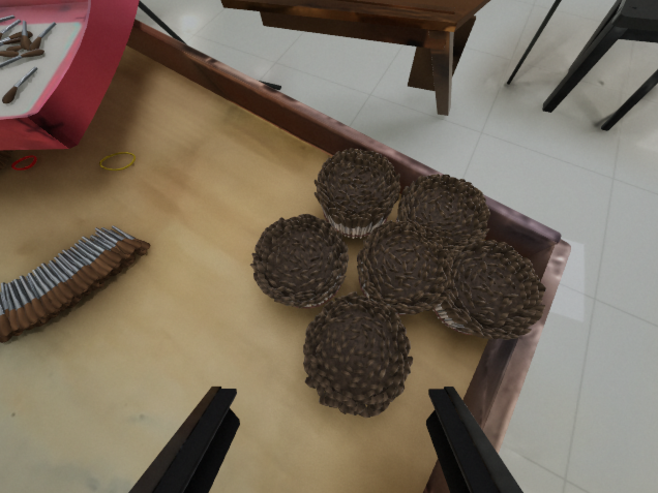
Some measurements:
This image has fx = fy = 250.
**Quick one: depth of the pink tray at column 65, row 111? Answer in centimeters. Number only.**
22.8

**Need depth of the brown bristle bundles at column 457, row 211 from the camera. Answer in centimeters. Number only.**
19.3

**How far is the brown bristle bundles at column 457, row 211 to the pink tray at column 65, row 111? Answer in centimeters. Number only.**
34.1

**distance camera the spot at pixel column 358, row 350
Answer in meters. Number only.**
0.163

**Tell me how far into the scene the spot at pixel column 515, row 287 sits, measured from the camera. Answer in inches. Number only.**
6.6

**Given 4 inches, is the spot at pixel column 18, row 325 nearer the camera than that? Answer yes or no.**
no

